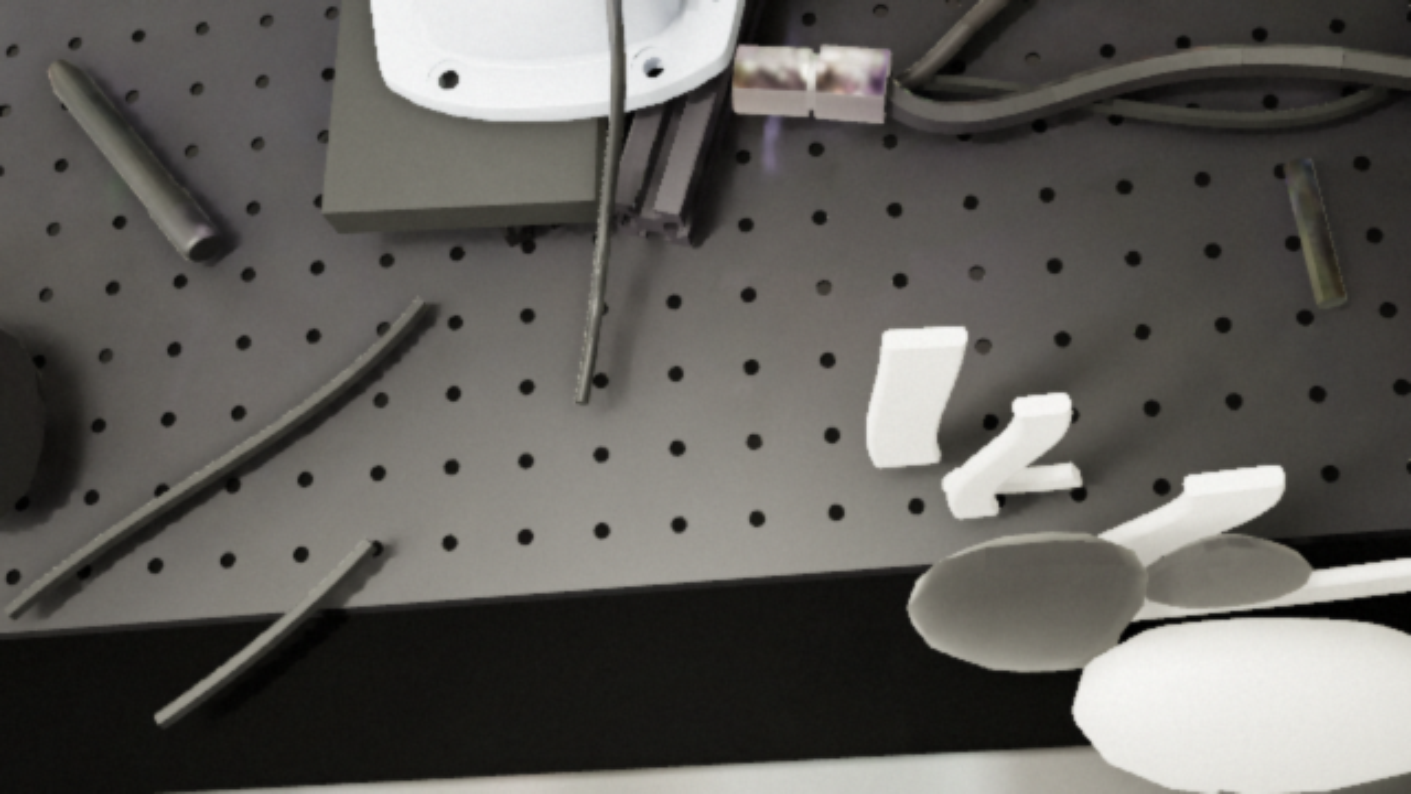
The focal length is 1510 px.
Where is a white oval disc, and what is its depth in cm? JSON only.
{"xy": [1182, 728], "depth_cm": 42.4}
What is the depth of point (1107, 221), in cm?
58.5
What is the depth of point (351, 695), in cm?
58.1
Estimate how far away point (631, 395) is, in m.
0.589
